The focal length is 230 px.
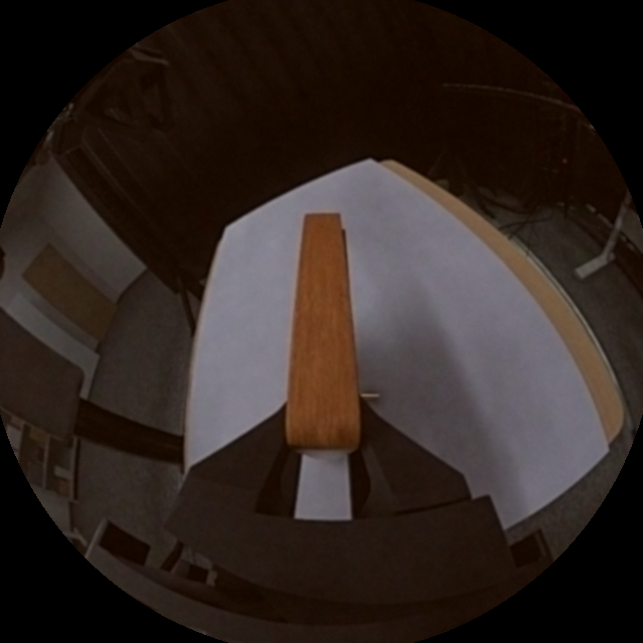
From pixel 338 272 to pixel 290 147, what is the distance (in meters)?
1.540

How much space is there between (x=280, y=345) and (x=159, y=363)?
5.791ft

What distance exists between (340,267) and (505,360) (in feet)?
0.666

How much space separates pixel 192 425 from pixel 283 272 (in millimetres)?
289

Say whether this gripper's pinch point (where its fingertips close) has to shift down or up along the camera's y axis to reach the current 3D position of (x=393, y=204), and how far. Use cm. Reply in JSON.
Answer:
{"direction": "up", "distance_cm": 25.6}

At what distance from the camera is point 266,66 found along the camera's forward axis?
2.341 feet

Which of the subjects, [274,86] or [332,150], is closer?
[274,86]

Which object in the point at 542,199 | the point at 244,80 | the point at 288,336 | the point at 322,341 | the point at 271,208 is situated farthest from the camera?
the point at 542,199

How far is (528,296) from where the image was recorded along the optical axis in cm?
19.2

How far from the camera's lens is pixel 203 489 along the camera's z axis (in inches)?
1.34

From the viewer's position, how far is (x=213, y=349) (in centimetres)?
35.2

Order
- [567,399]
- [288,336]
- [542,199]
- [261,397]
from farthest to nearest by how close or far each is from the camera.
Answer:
[542,199]
[288,336]
[261,397]
[567,399]

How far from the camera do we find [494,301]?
21.0 centimetres

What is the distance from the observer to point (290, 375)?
0.065 meters

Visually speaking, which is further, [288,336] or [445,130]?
[445,130]

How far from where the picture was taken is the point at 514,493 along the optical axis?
10.7cm

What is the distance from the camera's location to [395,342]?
23.8 centimetres

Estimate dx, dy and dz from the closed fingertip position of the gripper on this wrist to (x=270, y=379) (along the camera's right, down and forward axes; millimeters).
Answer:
(-66, 34, 163)

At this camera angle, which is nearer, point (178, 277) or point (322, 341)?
point (322, 341)

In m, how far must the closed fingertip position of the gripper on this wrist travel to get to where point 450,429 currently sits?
0.139

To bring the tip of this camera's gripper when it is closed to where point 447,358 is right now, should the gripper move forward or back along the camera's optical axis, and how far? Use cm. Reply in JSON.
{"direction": "forward", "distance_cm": 9.2}

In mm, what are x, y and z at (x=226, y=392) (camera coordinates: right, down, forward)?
(-132, 98, 291)

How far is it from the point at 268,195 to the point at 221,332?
1369 millimetres

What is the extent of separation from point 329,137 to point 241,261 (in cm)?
127.9

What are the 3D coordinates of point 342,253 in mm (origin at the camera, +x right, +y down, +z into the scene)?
(9, -29, 96)

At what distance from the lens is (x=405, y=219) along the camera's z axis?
0.341 meters

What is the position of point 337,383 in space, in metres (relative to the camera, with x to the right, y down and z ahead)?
(0.004, 0.017, 0.063)
